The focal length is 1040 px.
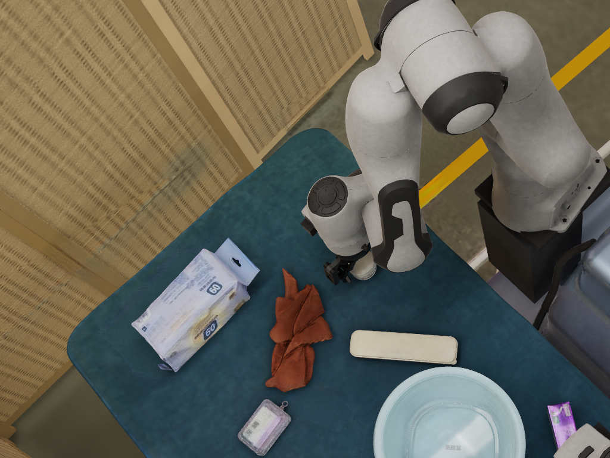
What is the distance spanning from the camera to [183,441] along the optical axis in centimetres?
197.5

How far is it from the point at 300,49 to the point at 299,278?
937 mm

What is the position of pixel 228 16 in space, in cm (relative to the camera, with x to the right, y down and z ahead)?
(-18.0, -49.9, 245.7)

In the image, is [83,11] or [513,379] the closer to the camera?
[513,379]

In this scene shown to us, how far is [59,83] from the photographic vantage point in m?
2.150

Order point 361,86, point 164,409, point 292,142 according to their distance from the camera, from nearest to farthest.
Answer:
point 361,86
point 164,409
point 292,142

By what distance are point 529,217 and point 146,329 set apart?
74.2 cm

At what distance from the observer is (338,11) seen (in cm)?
279.9

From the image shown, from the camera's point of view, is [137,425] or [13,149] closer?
[137,425]

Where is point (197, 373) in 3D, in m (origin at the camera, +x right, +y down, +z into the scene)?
(-0.208, 0.279, 2.017)

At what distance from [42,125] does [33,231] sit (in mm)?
293

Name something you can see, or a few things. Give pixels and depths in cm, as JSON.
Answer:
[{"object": "orange-brown cloth", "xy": [288, 350], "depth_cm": 196.7}, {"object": "clear small box", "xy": [260, 427], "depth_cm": 192.5}, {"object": "tissue pack", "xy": [173, 321], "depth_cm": 196.6}]

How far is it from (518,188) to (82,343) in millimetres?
917

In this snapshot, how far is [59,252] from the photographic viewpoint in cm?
248.9

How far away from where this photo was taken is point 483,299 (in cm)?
194.0

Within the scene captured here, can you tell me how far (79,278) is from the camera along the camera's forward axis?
8.644 ft

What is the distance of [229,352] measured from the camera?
6.619 feet

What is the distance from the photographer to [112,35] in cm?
219.1
